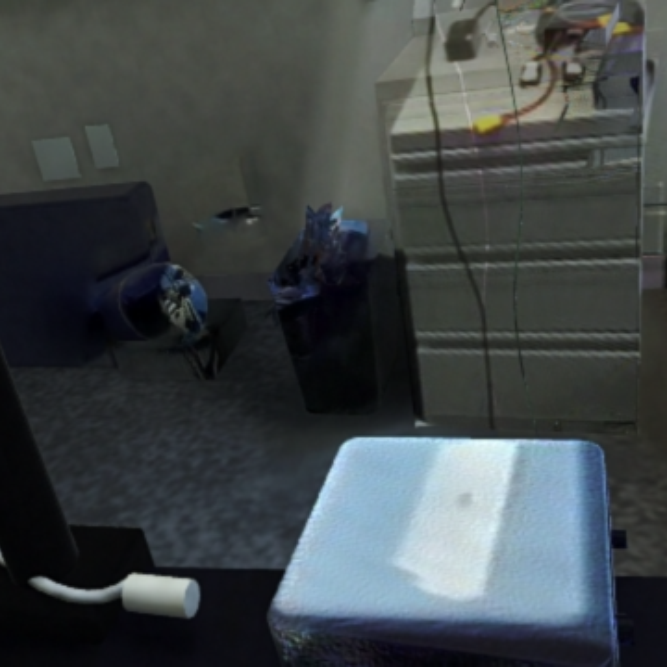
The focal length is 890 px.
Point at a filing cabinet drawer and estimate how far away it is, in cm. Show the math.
Position in the image: (467, 138)
Edge pixels: (387, 148), (637, 121)
Apparent size = √((637 − 387)² + (148 − 121)²) = 251 px
Real size ≈ 37.7 cm
Depth = focal length × real size / apparent size = 890 × 37.7 / 251 = 133.7 cm
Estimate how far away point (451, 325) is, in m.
1.62
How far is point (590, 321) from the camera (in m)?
1.51
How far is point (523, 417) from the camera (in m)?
1.65
